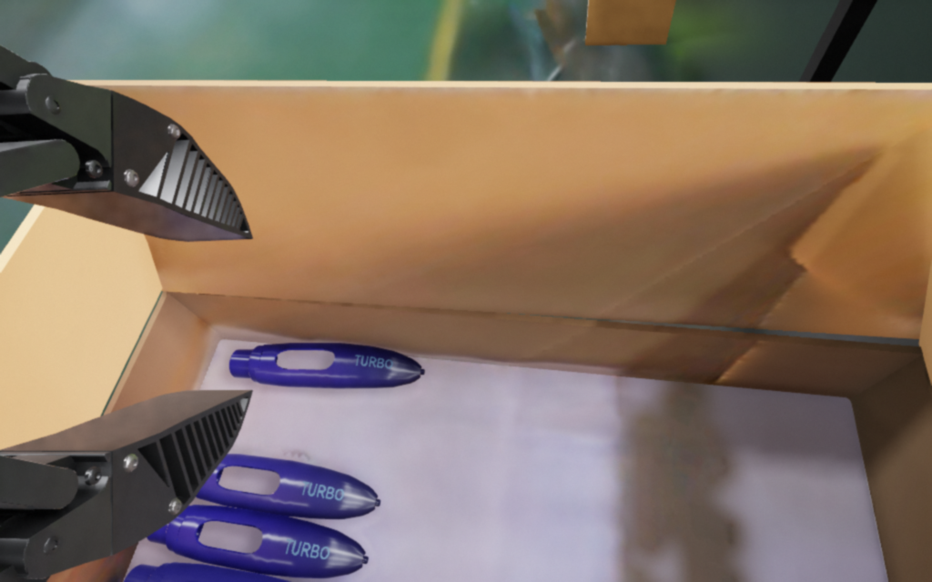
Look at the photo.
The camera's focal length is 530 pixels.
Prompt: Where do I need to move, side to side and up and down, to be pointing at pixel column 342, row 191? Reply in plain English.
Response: Move the gripper 7 mm right and 65 mm up.

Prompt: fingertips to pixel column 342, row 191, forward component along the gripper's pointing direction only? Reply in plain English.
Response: 107 mm forward.

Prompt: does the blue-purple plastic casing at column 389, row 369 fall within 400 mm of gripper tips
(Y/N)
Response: Y

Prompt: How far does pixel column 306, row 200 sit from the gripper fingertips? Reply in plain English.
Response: 132 mm, roughly.

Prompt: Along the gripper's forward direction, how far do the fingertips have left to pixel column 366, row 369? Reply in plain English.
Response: Approximately 244 mm.

